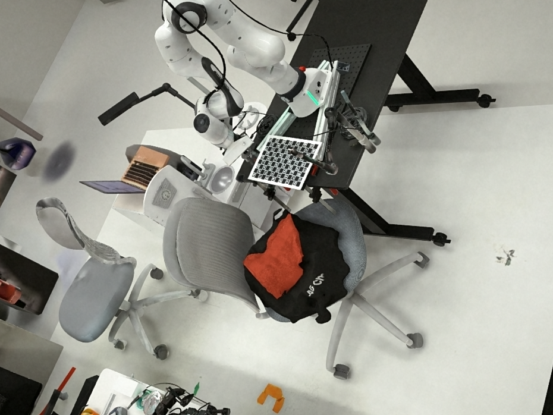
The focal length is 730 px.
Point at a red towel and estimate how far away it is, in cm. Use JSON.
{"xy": [281, 251], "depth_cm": 274.4}
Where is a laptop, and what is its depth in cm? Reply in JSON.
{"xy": [132, 178], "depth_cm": 340.4}
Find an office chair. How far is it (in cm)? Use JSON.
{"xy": [99, 285], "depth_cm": 389.4}
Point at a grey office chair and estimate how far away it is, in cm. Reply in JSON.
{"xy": [209, 228], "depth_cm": 290.2}
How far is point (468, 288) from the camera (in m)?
3.034
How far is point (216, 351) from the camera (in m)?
3.767
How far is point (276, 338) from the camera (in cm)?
355.4
